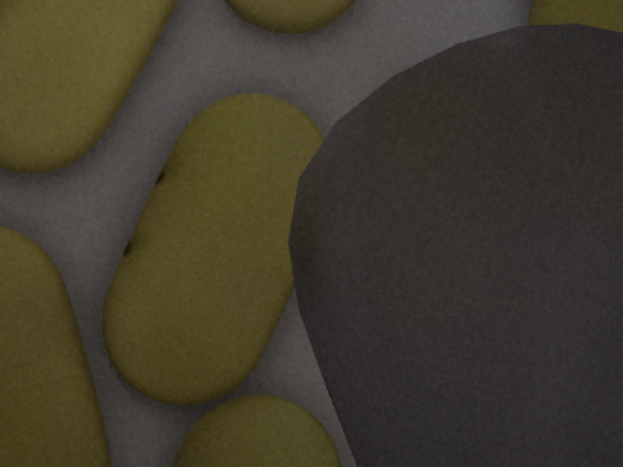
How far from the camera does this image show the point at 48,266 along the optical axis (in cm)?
27.9

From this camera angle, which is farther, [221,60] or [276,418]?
[221,60]

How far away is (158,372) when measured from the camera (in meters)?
0.273

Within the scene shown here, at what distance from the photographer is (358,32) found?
0.296 metres

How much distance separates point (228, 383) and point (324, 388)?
0.025 metres

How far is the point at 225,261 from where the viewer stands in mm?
275

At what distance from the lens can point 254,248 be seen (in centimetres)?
27.6

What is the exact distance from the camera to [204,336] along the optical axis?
27.3cm

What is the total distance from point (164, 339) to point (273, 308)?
28mm

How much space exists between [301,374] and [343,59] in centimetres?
8.2

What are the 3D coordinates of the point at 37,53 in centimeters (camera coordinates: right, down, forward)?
(-6.8, -4.5, 28.1)

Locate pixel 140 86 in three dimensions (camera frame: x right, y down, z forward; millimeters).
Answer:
(-44, -38, 293)

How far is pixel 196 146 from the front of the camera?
11.03 inches

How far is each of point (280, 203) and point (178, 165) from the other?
0.027 meters

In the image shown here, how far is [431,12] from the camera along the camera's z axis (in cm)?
29.7
